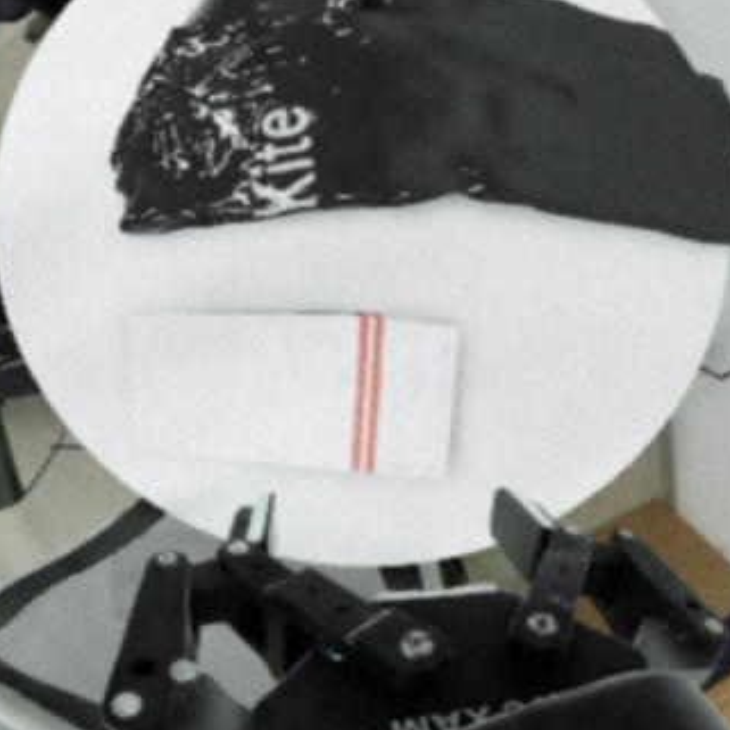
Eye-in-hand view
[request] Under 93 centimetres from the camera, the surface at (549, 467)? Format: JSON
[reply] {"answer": true}
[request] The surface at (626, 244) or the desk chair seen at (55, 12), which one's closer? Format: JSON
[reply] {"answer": "surface at (626, 244)"}
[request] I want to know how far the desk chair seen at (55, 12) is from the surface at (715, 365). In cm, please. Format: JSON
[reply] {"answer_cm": 174.2}
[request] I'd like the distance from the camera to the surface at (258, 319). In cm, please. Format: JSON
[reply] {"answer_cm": 38.3}
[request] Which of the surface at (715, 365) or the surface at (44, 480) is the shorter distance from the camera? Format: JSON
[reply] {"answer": "surface at (715, 365)"}
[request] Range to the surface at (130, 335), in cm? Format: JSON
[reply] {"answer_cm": 39.3}
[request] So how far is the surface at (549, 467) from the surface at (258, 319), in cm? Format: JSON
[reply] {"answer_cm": 33.0}
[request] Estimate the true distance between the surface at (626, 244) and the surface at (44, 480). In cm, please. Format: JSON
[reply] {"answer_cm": 179.5}
